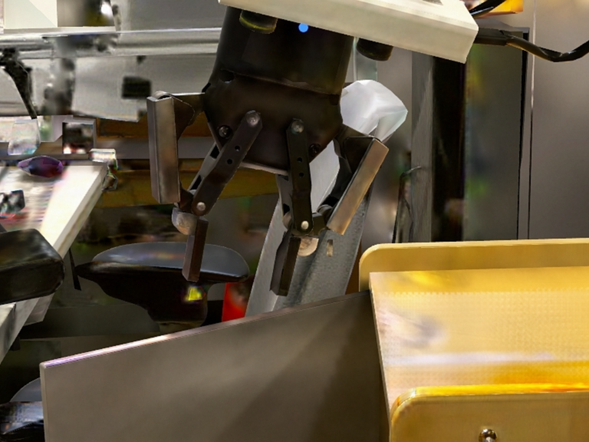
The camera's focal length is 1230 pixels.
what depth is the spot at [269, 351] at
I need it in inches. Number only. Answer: 33.2
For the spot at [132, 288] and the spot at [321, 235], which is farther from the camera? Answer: spot at [132, 288]
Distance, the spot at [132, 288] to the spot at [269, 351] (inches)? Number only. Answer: 37.8
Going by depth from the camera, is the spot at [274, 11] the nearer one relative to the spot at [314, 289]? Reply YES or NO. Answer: YES
